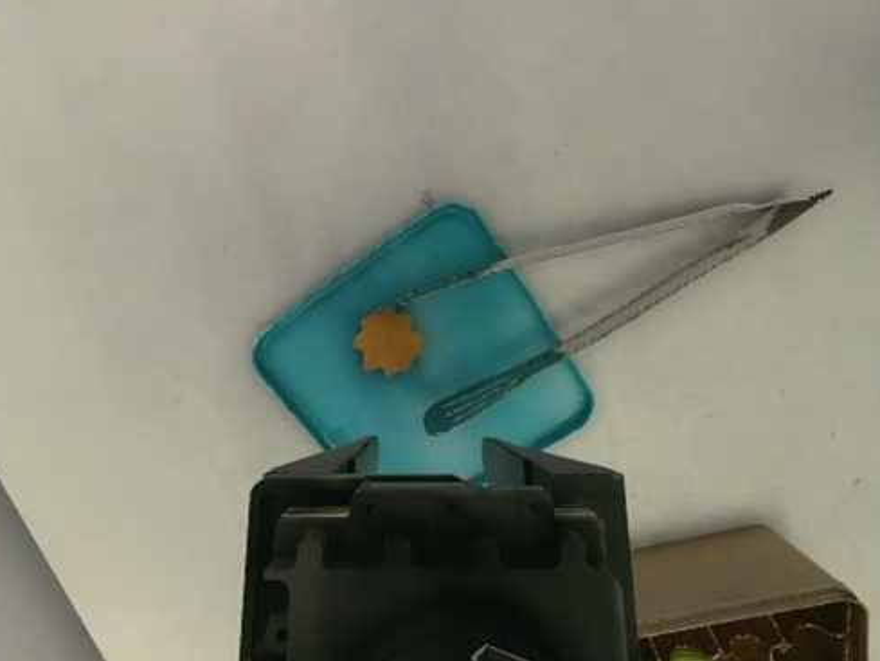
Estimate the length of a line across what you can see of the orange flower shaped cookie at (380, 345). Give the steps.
True size ≈ 3.5 cm
Opposite edges: (363, 353), (411, 331)
Size in pixels = √((411 - 363)² + (353 - 331)²) = 53 px
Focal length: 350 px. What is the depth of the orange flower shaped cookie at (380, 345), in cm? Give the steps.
Depth = focal length × true size / size in pixels = 350 × 3.5 / 53 = 23.1 cm
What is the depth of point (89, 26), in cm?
20.9
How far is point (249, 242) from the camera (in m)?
0.238
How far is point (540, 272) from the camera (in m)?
0.240
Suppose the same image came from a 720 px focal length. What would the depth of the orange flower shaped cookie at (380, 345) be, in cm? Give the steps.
Depth = focal length × true size / size in pixels = 720 × 3.5 / 53 = 47.5 cm
